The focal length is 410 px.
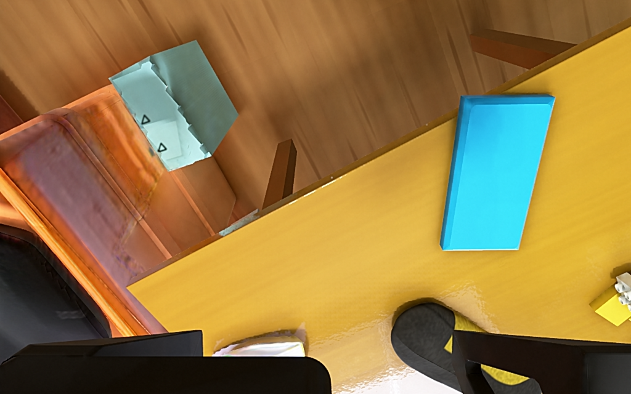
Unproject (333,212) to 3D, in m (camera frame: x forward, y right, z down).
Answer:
(0.346, 0.015, 0.013)

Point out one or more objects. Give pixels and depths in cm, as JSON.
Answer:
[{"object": "light blue rectangular block", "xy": [507, 149], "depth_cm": 30.7}]

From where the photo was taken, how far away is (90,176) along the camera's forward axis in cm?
45.2

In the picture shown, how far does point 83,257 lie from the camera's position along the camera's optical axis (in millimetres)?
395

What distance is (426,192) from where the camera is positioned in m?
0.339

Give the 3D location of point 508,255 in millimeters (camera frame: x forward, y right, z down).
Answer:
(366, 172, 52)

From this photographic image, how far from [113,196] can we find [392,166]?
1.093 feet

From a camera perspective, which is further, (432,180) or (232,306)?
(232,306)

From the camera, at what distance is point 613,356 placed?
88mm

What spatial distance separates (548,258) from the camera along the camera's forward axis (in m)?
0.368

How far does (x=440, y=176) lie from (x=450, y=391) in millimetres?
257

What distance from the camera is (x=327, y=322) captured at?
0.399 meters

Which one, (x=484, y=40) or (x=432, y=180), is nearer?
(x=432, y=180)

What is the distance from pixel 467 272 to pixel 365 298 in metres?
0.097

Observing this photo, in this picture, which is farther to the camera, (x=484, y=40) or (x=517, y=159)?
(x=484, y=40)

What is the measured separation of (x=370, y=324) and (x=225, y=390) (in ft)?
1.124

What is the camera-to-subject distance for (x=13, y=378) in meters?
0.081

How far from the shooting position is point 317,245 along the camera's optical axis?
361 mm
